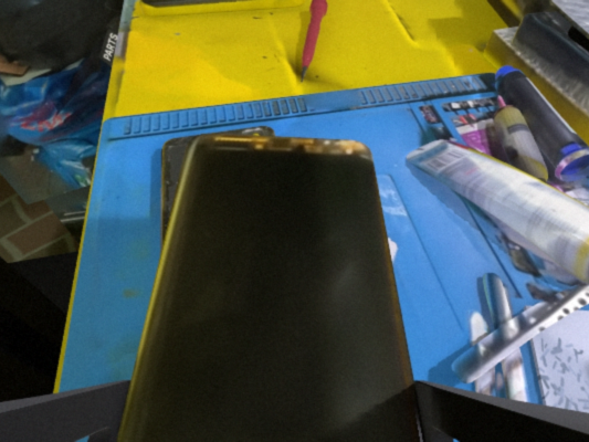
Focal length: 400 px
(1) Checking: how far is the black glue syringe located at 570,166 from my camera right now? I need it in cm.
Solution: 24 centimeters
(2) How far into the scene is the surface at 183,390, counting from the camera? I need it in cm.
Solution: 11 centimeters
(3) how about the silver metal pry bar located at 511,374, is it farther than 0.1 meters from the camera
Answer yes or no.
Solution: yes
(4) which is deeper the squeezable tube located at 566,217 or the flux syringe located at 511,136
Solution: the flux syringe
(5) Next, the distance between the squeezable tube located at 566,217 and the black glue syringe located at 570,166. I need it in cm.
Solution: 6 centimeters
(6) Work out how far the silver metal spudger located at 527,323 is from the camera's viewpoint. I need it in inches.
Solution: 7 inches
